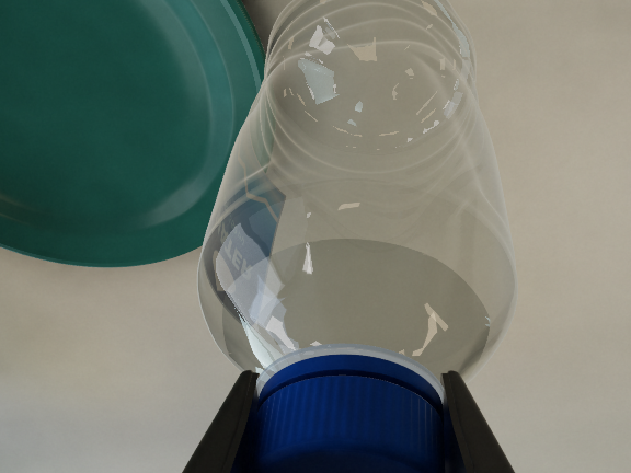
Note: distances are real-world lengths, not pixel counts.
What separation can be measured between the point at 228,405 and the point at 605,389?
30.3 centimetres

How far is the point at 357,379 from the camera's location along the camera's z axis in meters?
0.097

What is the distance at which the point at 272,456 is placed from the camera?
93 mm

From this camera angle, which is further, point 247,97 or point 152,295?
point 152,295

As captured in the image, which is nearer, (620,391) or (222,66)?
(222,66)

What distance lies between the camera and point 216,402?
0.391 m

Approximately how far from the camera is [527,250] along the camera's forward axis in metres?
0.290

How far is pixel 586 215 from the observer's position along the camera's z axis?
0.273 metres

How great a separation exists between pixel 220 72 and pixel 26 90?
78mm

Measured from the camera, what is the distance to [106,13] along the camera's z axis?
9.19 inches

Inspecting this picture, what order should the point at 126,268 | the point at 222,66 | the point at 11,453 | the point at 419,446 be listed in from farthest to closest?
the point at 11,453 > the point at 126,268 > the point at 222,66 > the point at 419,446

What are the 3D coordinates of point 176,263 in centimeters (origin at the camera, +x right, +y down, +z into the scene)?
(-6.4, 1.3, 31.8)

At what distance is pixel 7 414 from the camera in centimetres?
42.1

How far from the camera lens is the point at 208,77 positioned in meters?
0.241

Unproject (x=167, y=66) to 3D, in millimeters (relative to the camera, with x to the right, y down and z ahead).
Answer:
(-53, -61, 244)

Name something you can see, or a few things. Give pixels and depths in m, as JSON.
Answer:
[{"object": "clear bottle", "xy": [308, 207], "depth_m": 0.106}]

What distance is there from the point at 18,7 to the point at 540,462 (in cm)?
36.2

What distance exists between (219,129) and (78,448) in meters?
0.282
